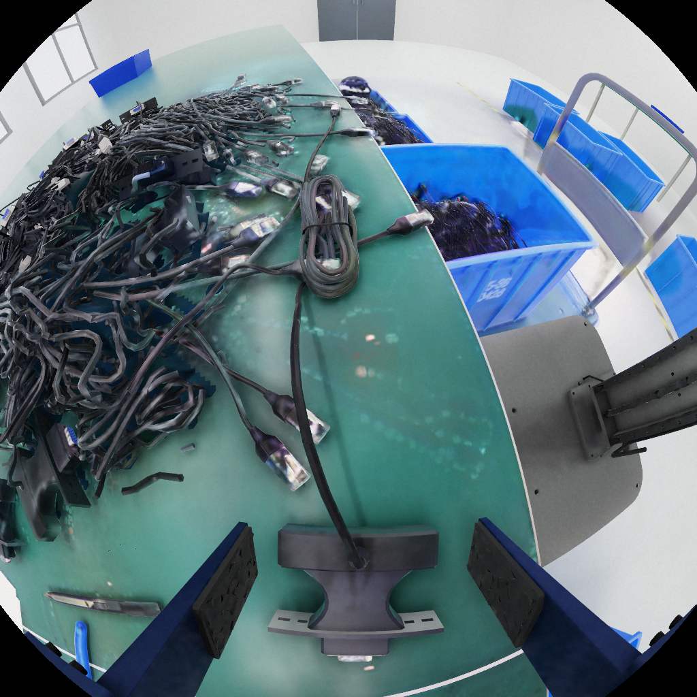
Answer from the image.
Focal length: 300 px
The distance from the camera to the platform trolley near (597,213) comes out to 65.4 cm.
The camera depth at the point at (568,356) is 57.1 cm.
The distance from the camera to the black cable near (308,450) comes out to 9.9 cm.
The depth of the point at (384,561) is 11.0 cm.
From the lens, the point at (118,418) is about 12.9 cm away.
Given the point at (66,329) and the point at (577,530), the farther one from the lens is the point at (577,530).
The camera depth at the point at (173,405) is 15.8 cm.
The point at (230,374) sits 15.9 cm from the camera.
